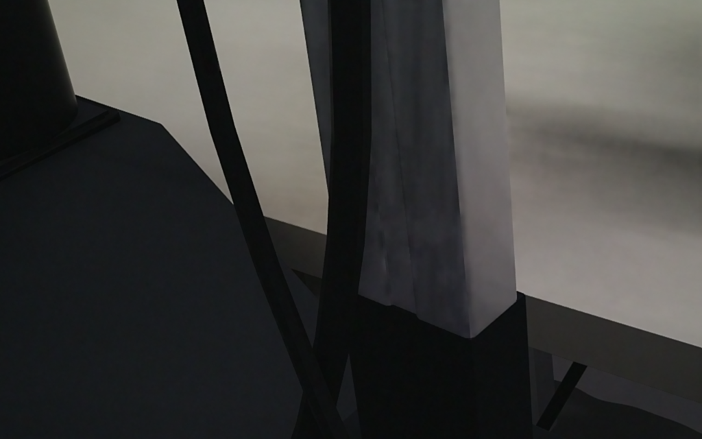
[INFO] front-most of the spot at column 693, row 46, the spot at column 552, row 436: spot at column 552, row 436
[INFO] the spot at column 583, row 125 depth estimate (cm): 55.7
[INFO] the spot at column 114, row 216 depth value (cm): 46.7
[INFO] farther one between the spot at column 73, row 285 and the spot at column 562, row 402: spot at column 562, row 402
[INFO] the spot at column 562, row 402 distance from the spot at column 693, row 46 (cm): 82.1
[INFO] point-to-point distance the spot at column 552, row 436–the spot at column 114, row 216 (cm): 20.9
